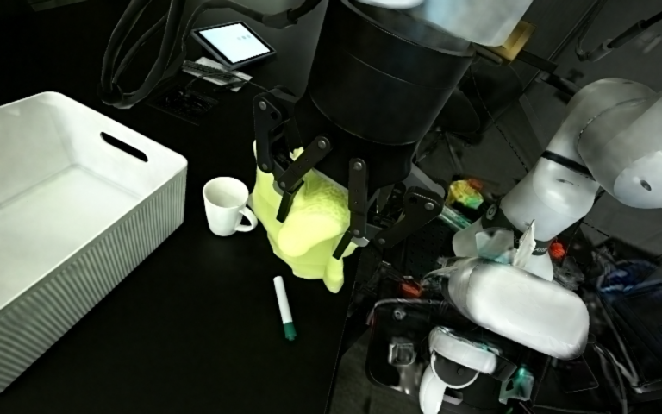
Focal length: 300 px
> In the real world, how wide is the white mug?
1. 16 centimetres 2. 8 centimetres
2.
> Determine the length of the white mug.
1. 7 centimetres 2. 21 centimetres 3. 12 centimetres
3.
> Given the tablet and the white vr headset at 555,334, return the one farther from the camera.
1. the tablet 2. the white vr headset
1.
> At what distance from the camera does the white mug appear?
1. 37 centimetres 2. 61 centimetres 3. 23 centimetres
2.
